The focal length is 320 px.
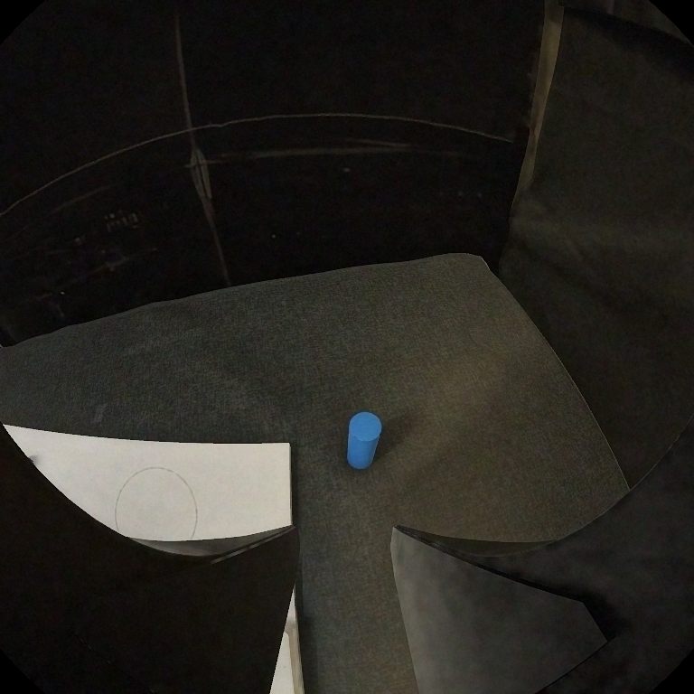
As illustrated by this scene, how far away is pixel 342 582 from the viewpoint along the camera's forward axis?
141 mm

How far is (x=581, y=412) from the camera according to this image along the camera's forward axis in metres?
0.206

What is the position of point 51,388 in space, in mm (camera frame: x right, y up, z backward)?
(-280, -39, -207)

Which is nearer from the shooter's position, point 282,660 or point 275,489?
point 282,660

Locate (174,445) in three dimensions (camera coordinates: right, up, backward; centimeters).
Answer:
(-11.3, -6.5, -18.1)

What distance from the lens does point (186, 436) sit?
0.634 feet

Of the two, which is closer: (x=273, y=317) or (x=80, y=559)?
(x=80, y=559)

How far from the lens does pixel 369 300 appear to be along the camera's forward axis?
0.275m

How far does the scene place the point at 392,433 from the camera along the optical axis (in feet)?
0.657

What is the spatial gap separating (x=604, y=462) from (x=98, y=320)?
480mm

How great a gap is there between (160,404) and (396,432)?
0.567 feet

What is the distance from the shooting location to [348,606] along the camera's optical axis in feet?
0.434

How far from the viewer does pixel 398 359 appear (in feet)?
0.780

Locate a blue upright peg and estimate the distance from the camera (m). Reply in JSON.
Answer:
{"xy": [359, 444], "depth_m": 0.151}

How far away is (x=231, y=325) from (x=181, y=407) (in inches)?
3.17

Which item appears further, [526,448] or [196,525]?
[526,448]

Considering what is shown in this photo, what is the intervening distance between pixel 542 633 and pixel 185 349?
0.882 ft

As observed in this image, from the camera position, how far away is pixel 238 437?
0.195m
